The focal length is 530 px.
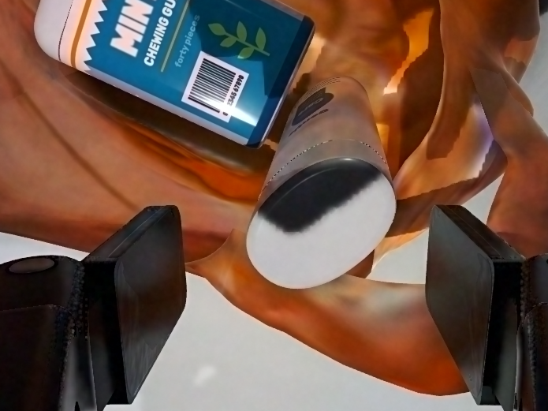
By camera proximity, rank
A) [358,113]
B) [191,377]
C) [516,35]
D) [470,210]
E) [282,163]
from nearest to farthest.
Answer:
1. [282,163]
2. [358,113]
3. [516,35]
4. [470,210]
5. [191,377]

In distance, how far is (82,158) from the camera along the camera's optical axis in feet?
0.703

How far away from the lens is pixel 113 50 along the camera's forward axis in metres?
0.198

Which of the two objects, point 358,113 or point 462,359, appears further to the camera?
point 358,113

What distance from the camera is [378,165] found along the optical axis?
0.124 meters

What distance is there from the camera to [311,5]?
0.744 feet

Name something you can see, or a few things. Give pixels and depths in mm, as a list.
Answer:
- pale pinkish bottle [307, 124]: 168 mm

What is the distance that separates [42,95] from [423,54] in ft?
0.501

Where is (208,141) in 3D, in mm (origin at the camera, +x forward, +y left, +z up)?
(253, 31, 30)

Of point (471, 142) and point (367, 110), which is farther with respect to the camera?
point (367, 110)

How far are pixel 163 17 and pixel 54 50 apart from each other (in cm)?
4.3

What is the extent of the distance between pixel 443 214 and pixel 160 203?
14.4 cm

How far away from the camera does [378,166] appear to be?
0.406ft

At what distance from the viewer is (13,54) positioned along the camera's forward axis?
0.648 ft

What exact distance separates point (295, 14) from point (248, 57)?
0.076 ft

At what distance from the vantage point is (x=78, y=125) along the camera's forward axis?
0.220 metres

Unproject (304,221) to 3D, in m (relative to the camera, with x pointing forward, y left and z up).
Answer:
(0.129, -0.008, -0.004)

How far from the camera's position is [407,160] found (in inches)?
6.18
